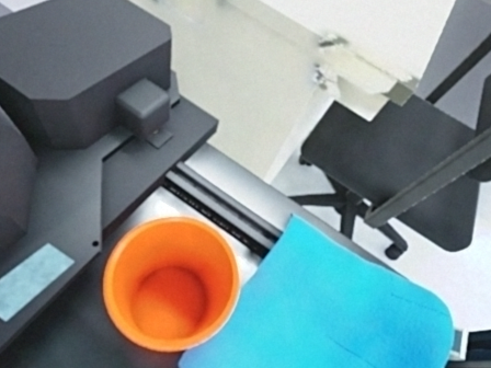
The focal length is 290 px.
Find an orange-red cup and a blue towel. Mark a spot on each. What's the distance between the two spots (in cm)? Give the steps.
Orange-red cup: pixel (163, 272), depth ~ 20.1 cm
Blue towel: pixel (312, 338), depth ~ 18.4 cm
Difference in the image plane ~ 10.5 cm
Depth difference = 20.1 - 18.4 = 1.7 cm
Straight-line distance = sqrt(difference in the image plane**2 + depth difference**2) = sqrt(10.5**2 + 1.7**2) = 10.6 cm
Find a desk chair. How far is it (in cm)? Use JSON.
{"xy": [434, 180], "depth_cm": 54.4}
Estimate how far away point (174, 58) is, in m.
0.65
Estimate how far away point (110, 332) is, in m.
0.18
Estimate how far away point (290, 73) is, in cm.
52.2
